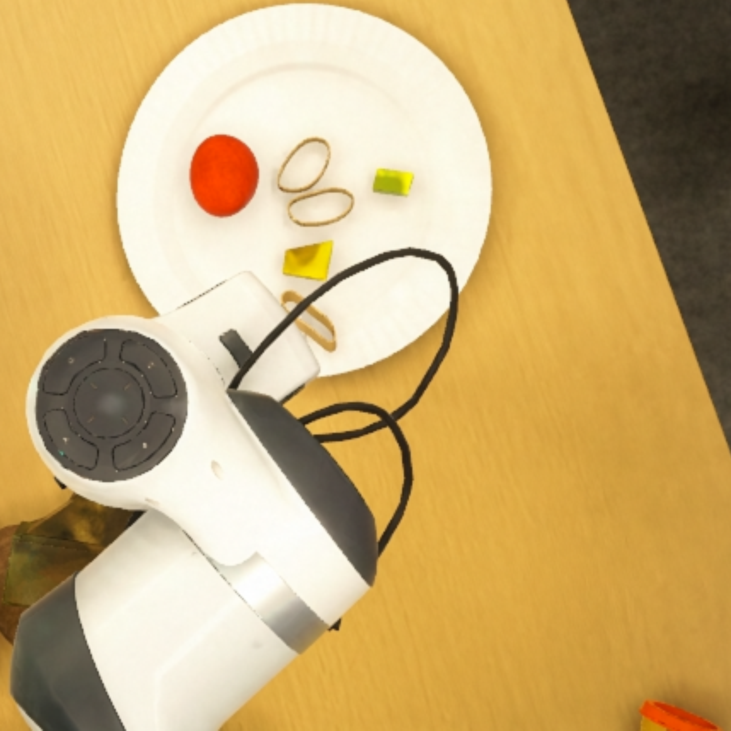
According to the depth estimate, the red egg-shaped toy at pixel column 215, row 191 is 1.8 metres from the camera.
